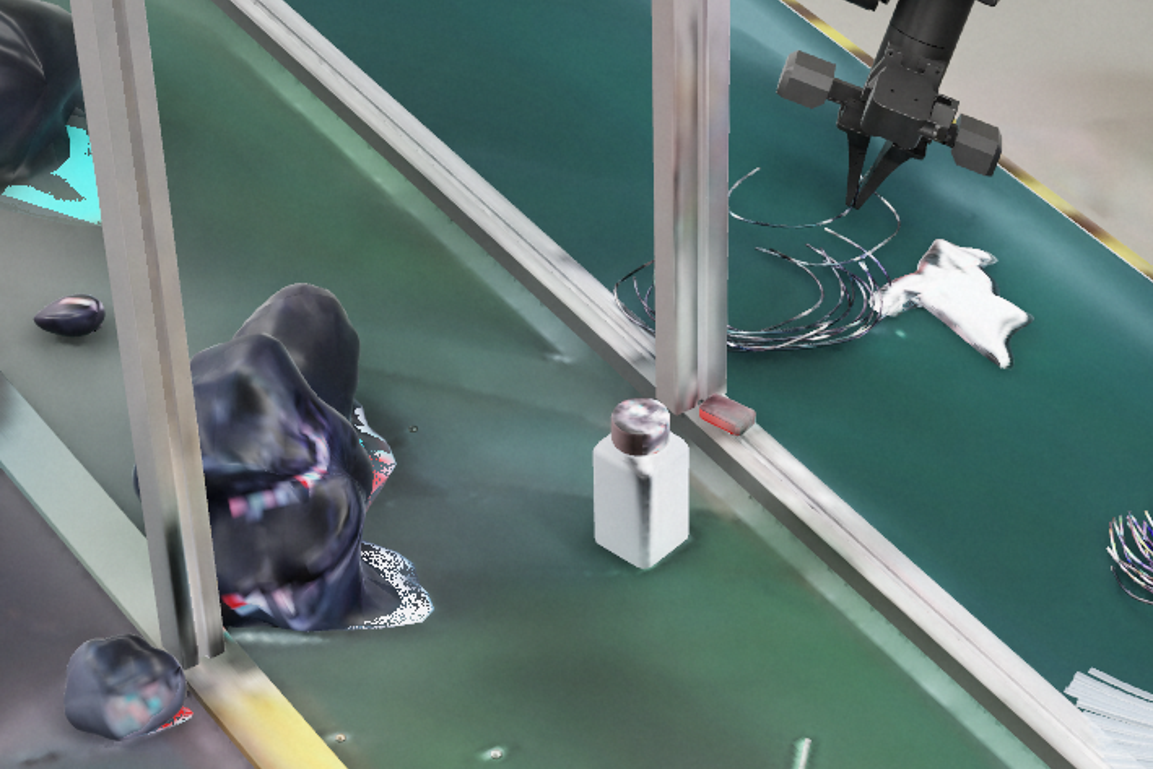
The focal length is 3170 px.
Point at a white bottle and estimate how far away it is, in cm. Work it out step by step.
Pixel: (654, 529)
Edge pixels: (593, 500), (687, 500)
Span in the image = 687 - 593 = 94 px
Actual span ≈ 6.8 cm
Depth = focal length × actual span / span in the image = 3170 × 6.8 / 94 = 229.3 cm
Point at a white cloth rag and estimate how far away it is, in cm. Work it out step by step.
Pixel: (978, 306)
Edge pixels: (913, 273), (1028, 325)
Span in the image = √((1028 - 913)² + (325 - 273)²) = 126 px
Actual span ≈ 10.5 cm
Depth = focal length × actual span / span in the image = 3170 × 10.5 / 126 = 264.2 cm
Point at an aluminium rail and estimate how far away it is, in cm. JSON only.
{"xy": [1009, 701], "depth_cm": 219.3}
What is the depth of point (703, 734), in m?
2.189
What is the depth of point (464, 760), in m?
2.163
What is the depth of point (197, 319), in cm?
251.4
